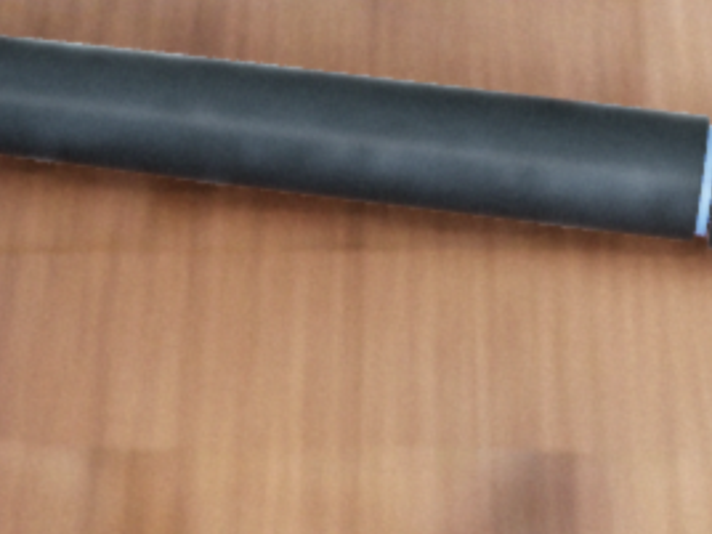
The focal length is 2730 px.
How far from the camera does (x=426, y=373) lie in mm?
259

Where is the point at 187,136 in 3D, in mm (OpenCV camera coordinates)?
(-17, -13, 269)

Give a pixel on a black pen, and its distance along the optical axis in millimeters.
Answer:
(86, 86), 270 millimeters

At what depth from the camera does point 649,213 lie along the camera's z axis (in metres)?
0.266

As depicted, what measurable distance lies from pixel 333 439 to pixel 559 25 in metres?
0.065

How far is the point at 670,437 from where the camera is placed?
254 mm

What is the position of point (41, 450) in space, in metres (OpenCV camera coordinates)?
(-0.029, 0.017, 0.251)

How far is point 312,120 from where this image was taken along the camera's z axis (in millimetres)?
267

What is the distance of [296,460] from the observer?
0.824ft

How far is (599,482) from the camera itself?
250 millimetres

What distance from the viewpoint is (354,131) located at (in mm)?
267

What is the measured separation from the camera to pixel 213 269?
0.268 meters

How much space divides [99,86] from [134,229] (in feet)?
0.048
